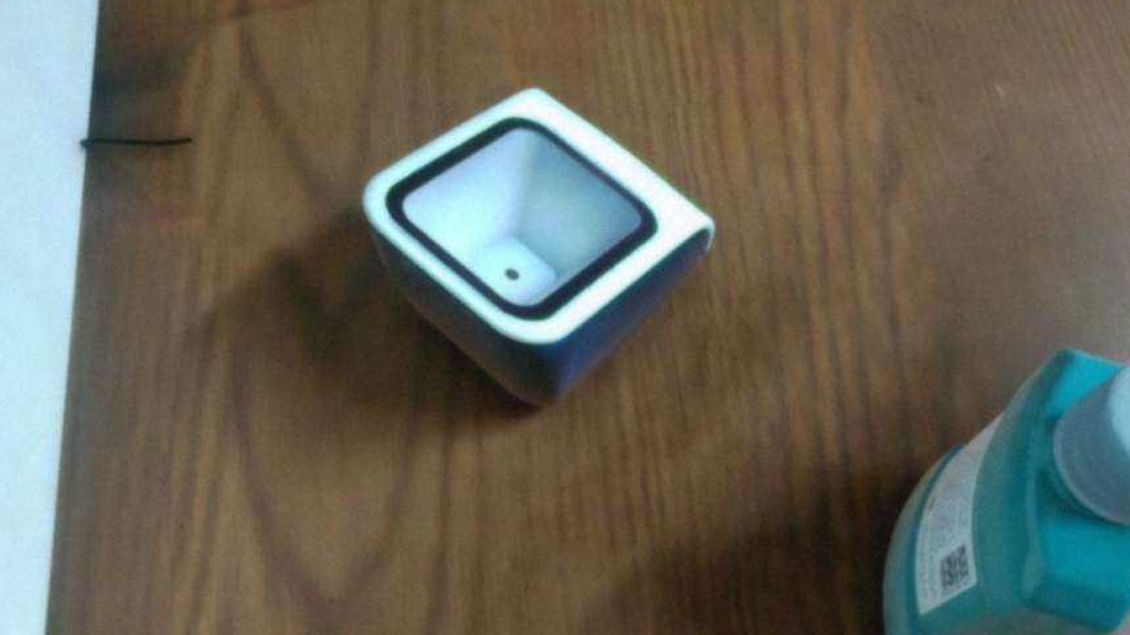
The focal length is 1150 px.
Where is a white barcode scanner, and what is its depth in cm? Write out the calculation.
Location: (607, 246)
Edges: (426, 143), (637, 329)
Apparent size = √((637 − 426)² + (329 − 143)²) = 281 px
True size ≈ 10.5 cm
Depth = focal length × true size / apparent size = 1150 × 10.5 / 281 = 43.0 cm
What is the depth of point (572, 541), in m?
0.424
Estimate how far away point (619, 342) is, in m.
0.440
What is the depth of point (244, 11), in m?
0.540
